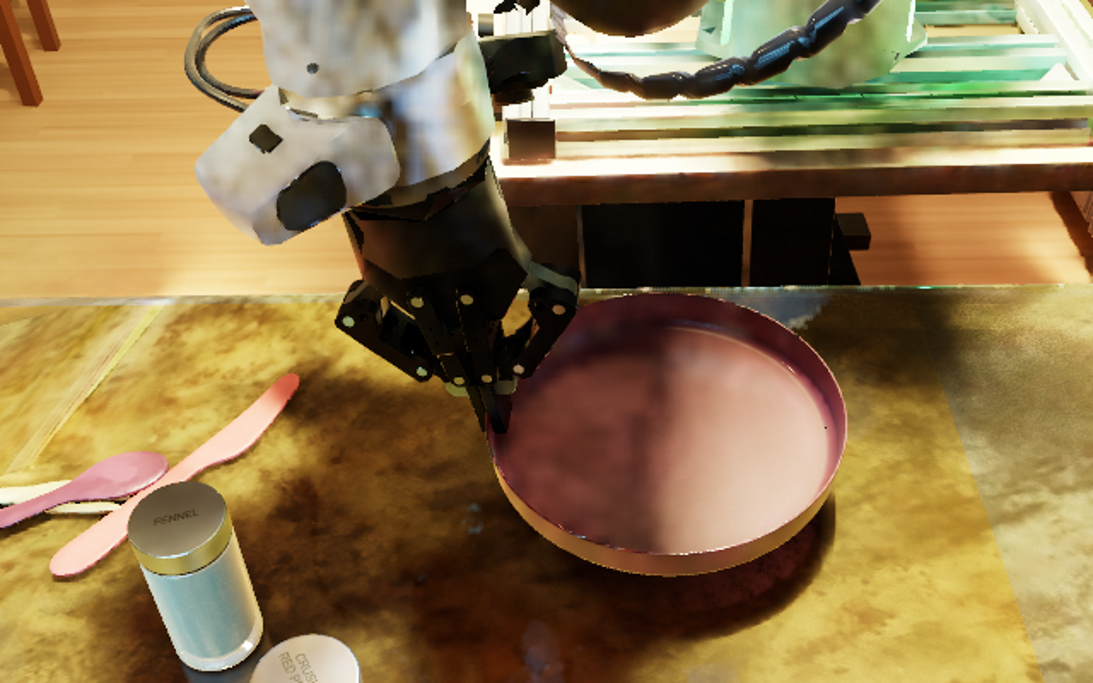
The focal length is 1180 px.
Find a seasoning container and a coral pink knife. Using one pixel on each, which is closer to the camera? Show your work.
Seasoning container: at (222, 595), depth ≈ 53.6 cm
Coral pink knife: at (272, 402), depth ≈ 69.5 cm
Depths: 53.6 < 69.5
Closer to the camera: seasoning container
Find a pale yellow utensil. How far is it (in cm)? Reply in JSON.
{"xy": [24, 492], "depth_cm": 64.7}
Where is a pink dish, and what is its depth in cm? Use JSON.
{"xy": [757, 419], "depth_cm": 64.4}
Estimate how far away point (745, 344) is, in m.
0.687
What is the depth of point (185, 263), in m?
2.265
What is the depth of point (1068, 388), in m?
0.697
